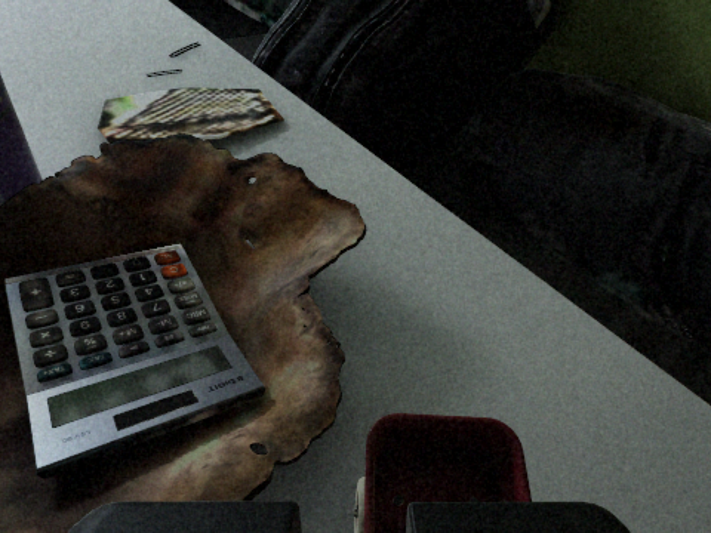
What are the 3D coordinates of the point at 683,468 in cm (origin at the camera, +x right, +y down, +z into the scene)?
(18.0, 11.1, 27.7)

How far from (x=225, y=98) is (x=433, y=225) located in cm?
30.0

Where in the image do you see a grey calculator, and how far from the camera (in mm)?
(162, 335), 299 mm

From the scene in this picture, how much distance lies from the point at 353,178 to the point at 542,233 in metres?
0.41

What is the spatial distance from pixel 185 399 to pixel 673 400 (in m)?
0.28

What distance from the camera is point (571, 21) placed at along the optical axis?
924mm

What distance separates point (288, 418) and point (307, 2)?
0.76 m

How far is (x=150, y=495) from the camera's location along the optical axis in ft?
0.71

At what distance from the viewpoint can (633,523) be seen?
0.25m

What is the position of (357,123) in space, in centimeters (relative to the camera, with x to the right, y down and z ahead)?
(0.4, -20.1, 74.6)

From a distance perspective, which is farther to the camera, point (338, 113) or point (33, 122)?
point (338, 113)

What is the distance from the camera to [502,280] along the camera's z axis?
1.280 ft

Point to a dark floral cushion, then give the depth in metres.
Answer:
[619,194], 0.692 metres

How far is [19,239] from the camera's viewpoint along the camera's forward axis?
1.123 ft

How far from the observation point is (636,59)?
2.770ft

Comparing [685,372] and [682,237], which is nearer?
[685,372]

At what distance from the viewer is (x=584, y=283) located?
71.2cm

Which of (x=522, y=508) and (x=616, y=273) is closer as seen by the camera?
(x=522, y=508)

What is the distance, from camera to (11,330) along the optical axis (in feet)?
1.01
